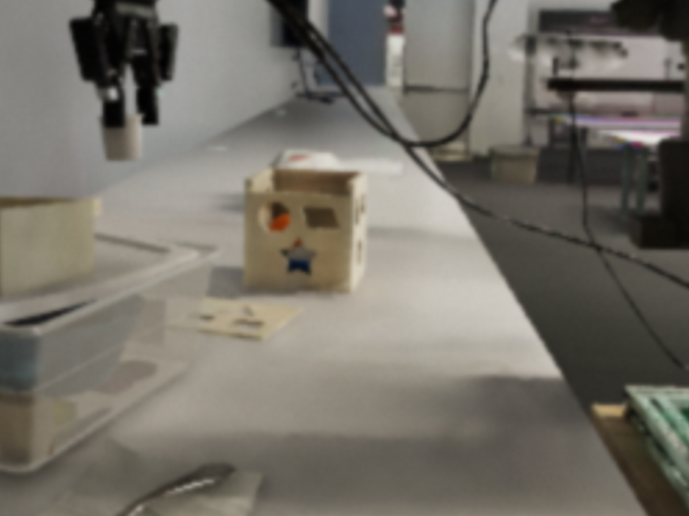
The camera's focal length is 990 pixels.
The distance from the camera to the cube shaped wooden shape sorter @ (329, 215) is 1.37 m.
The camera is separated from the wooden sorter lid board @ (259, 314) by 1.13 m.
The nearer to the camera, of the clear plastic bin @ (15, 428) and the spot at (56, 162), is the clear plastic bin @ (15, 428).
